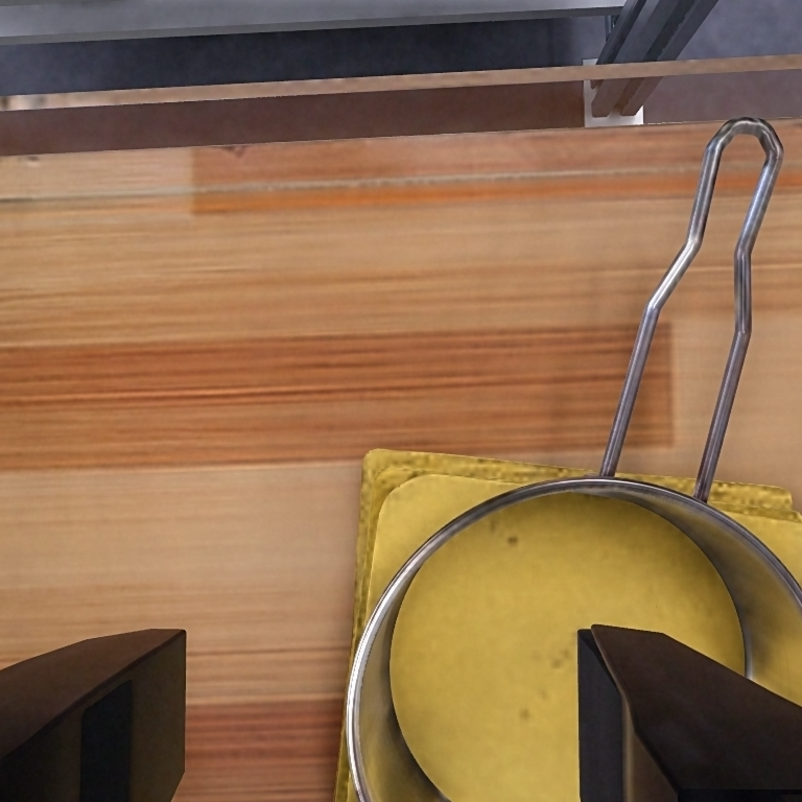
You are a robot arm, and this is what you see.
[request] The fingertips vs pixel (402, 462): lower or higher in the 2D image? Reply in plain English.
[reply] The fingertips are lower in the 2D image.
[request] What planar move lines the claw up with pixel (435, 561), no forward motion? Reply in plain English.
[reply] The end effector points straight at pixel (435, 561) after shifting 0.7 cm to the right and 0.1 cm up.
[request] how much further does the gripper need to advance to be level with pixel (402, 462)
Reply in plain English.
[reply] Only counting the approach direction, pixel (402, 462) is forward of the fingertip plane by 7.9 cm.
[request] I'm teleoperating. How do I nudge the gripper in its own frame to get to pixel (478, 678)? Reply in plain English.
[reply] The TCP reaches pixel (478, 678) after a tool-frame translation of 1.8 cm to the right, 2.7 cm down and 7.6 cm forward.
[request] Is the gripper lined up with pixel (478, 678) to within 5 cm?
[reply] yes
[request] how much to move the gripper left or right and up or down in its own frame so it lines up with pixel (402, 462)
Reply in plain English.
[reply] The alignment correction needed for pixel (402, 462) in the gripper frame is 0.1 cm to the left and 2.5 cm up.
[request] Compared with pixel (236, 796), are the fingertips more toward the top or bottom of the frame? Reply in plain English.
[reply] The fingertips are nearer the top of the frame than pixel (236, 796).
